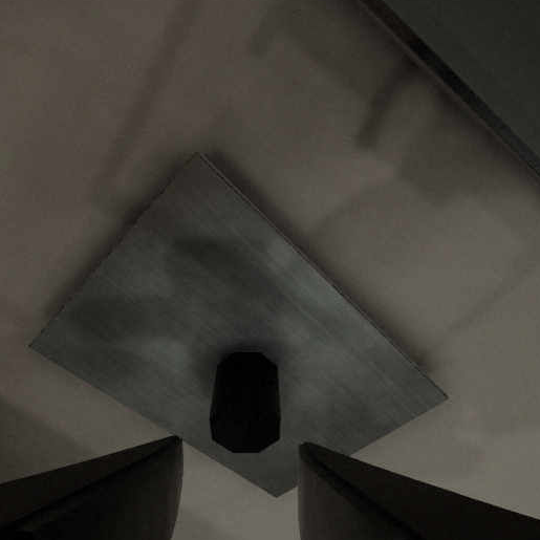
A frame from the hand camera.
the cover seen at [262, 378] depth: 107 mm
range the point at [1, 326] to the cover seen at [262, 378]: 94 mm
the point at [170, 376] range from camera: 122 mm
